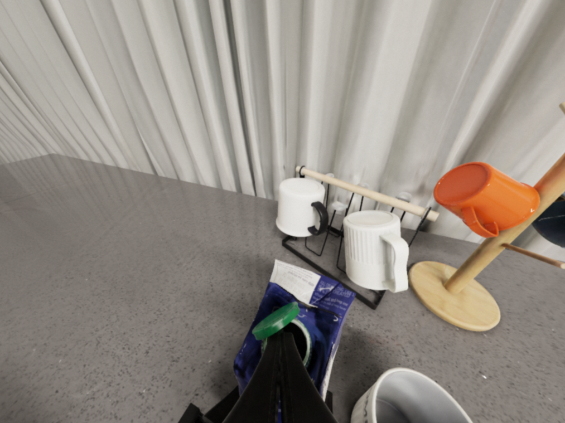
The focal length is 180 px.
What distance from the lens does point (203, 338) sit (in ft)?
0.90

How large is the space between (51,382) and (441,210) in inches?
29.85

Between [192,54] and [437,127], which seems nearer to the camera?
[437,127]

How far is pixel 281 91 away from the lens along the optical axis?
1.363 feet

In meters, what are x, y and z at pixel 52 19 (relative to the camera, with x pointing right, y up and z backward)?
(-0.665, 0.557, -0.505)

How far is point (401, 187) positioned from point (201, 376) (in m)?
0.52

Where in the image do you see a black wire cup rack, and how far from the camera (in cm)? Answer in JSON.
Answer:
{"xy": [359, 190], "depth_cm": 29.7}

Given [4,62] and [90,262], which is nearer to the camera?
[90,262]

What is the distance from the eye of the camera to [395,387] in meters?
0.19

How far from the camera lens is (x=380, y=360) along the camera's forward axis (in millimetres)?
253

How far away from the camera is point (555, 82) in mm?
267

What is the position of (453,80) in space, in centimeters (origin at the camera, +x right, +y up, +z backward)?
(28.9, 22.3, -30.1)

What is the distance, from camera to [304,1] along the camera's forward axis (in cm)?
31.9

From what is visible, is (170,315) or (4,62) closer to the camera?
(170,315)

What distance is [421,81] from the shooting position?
343 millimetres

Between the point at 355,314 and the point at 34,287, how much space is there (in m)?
0.60

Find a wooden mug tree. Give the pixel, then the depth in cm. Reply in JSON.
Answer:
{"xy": [439, 294], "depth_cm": 31.9}

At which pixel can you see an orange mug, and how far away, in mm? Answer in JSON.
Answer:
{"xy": [486, 203], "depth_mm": 206}

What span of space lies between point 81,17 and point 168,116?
30.5 cm

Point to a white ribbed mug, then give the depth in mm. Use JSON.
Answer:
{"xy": [376, 268], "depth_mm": 247}

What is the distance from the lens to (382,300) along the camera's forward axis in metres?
0.32
